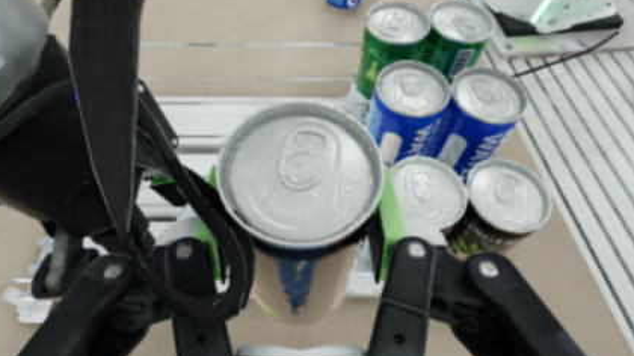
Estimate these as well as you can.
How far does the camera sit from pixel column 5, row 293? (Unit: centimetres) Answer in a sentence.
Seen from the camera, pixel column 5, row 293 lies at a depth of 30.6 cm.
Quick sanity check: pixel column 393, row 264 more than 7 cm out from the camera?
yes
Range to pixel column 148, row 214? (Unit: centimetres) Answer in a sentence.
The camera sees pixel column 148, row 214 at a depth of 38.0 cm.
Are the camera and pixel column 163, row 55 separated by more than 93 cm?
no
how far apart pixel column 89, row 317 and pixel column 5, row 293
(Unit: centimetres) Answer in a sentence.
A straight line from pixel column 89, row 317 to pixel column 5, row 293 would be 27.3 cm long.
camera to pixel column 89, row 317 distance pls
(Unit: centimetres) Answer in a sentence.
The distance from the camera to pixel column 89, row 317 is 10.3 cm.
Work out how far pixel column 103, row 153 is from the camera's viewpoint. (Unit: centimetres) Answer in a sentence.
Looking through the camera, pixel column 103, row 153 is about 10.0 cm away.
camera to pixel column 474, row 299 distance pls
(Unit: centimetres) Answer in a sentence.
Relative to the camera, pixel column 474, row 299 sits at a depth of 11.8 cm.
